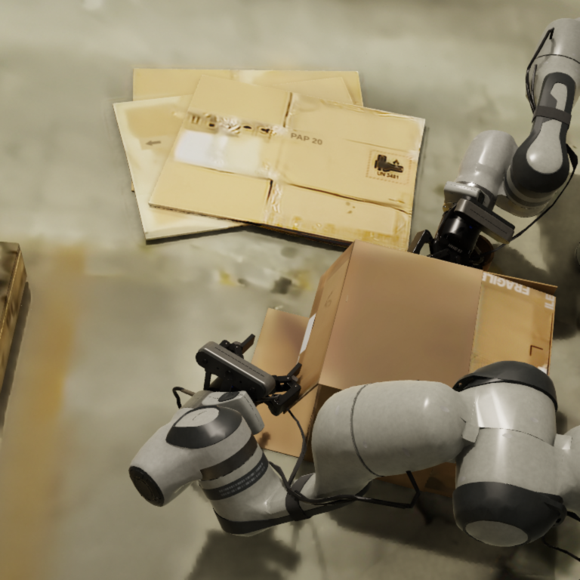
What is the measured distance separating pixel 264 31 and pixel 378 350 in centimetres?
110.3

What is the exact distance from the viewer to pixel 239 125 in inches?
80.31

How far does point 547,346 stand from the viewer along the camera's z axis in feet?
4.972

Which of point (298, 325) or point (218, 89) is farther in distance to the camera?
point (218, 89)

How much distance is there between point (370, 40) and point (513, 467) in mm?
1503

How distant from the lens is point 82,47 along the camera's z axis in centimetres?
217.7

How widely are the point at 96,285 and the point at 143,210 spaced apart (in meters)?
0.198

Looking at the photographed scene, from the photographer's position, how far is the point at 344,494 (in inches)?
45.08

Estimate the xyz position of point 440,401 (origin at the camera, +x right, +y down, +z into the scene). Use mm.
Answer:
(167, 123, 1035)

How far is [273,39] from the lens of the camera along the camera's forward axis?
225.4cm

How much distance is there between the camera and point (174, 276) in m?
1.823

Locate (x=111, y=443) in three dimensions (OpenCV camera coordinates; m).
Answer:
(-0.307, 0.264, 1.607)

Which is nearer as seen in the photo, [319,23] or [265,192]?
[265,192]

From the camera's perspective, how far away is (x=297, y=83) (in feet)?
7.054

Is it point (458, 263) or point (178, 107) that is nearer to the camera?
point (458, 263)

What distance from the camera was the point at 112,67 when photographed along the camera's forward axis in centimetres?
214.7

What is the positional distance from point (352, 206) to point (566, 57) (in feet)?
1.662
